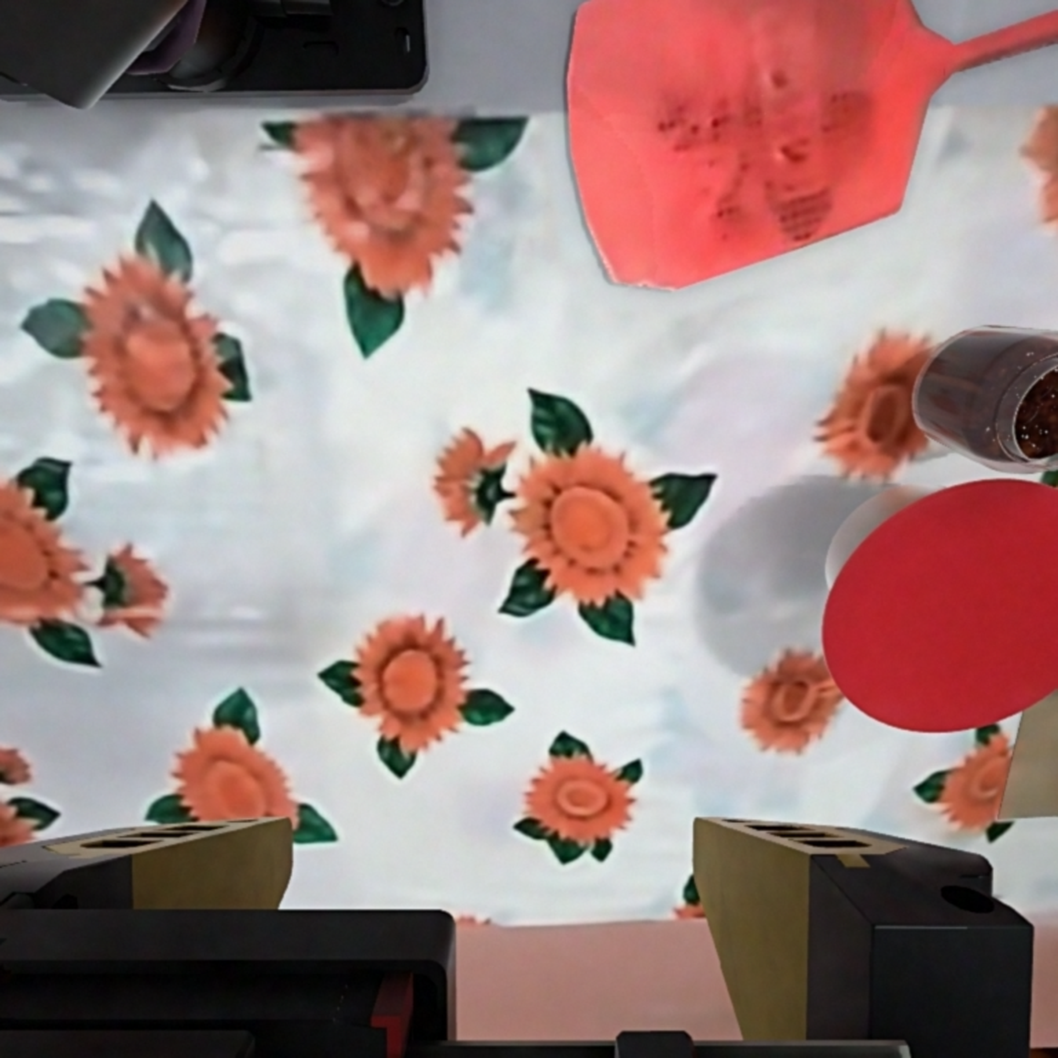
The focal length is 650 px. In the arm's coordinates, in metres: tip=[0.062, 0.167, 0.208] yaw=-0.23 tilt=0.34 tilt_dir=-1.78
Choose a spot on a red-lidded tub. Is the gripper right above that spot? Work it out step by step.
Red-lidded tub: at (951, 593)
Going straight down, the gripper lands at: (511, 505)
Error right in the picture ≈ 0.208 m
Error up in the picture ≈ -0.015 m
Picture right, in the arm's axes = (cos(yaw), sin(yaw)) = (cos(-0.23), sin(-0.23)) = (0.974, -0.228)
Picture up, in the arm's axes = (-sin(yaw), cos(yaw)) = (0.228, 0.974)
Move = error right · picture right + error up · picture up = 0.208 · (0.974, -0.228) + (-0.015) · (0.228, 0.974) = (0.199, -0.062) m
Goal = tip + move = (0.062, 0.167) + (0.199, -0.062) = (0.261, 0.105) m
Length of the move = √(0.199² + (-0.062)²) = 0.208 m
Lined up (within 0.02 m)? 0.208 ≥ 0.02, so no
